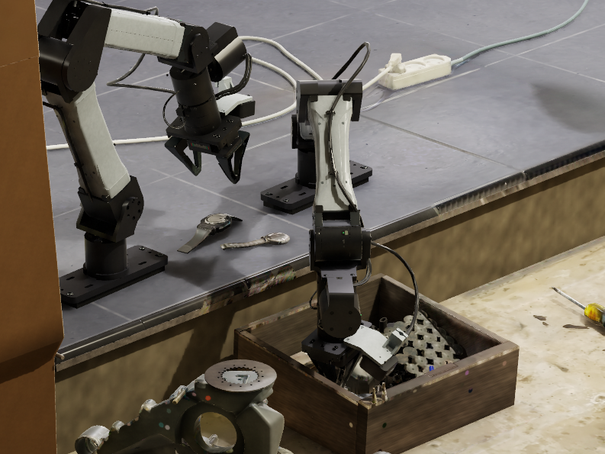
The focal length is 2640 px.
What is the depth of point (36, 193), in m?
3.57
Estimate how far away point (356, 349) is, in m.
3.80
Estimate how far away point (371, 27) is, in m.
4.98
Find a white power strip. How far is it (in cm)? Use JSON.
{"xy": [421, 66], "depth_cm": 469.5}
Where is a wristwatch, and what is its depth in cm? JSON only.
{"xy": [216, 224], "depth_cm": 408.2}
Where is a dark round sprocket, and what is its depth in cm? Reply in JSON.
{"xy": [266, 375], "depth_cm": 349.5}
